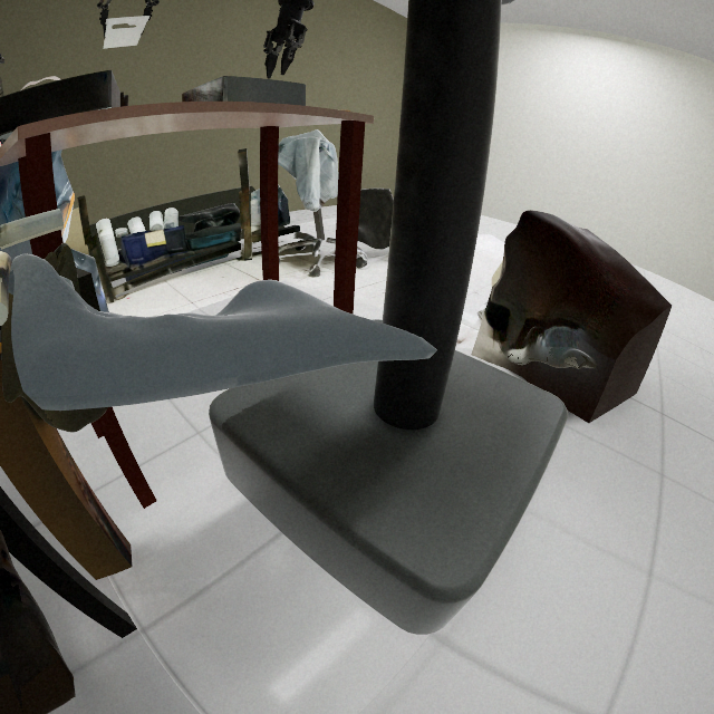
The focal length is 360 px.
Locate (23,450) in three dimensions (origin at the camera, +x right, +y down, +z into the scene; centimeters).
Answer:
(-49.0, 13.7, 36.0)

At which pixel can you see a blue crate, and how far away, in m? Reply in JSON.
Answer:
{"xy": [158, 240], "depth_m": 1.747}

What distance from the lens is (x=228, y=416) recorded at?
63.3 cm

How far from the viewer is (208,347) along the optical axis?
0.27 metres

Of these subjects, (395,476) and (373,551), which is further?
(395,476)

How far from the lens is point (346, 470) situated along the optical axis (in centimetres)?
54.9

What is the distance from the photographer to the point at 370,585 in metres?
0.47

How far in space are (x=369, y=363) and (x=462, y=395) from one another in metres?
0.22

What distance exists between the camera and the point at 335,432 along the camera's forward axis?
621 mm

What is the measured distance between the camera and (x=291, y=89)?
23.48 inches

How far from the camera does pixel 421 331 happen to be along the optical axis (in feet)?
1.74

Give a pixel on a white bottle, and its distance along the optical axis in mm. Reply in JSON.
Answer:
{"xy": [105, 233], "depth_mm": 1520}

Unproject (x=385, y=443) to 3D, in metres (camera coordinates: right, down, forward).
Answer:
(0.048, 0.147, 0.604)

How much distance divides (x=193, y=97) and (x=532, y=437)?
3.218ft

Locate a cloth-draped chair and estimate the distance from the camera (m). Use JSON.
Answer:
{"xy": [312, 179], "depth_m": 1.632}

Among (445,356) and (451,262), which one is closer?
(451,262)

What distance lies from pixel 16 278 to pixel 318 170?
1656 millimetres

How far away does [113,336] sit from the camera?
0.24m

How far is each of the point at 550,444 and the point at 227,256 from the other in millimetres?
2217

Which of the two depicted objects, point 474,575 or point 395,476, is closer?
point 474,575
